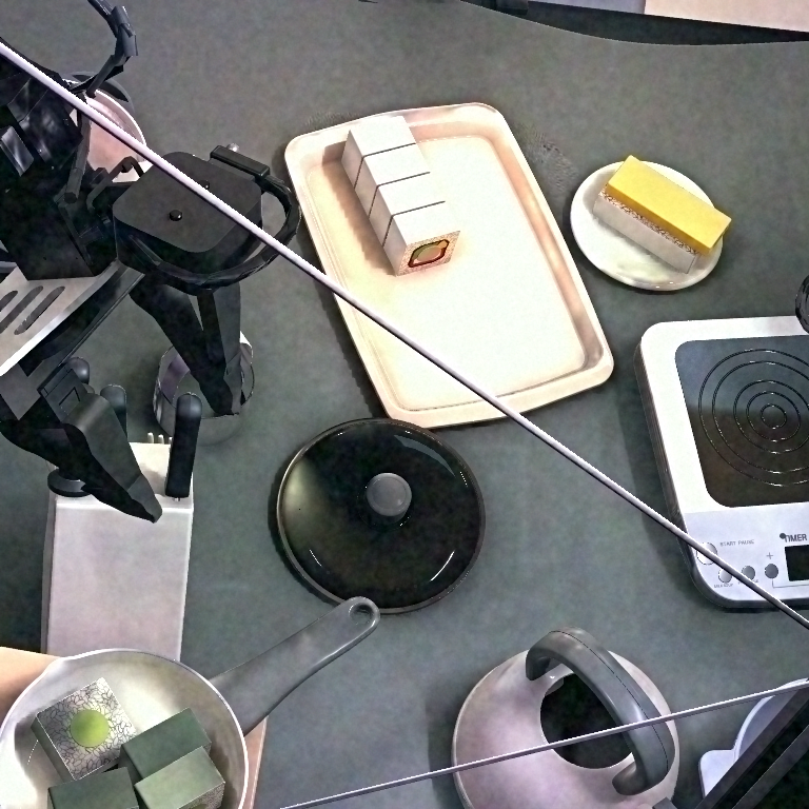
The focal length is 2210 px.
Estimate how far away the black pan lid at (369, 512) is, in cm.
127.3
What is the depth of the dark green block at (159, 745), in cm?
107.8
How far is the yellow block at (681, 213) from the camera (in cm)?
139.7
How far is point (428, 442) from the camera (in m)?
1.288
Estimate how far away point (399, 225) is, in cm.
133.5
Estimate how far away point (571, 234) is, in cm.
141.1
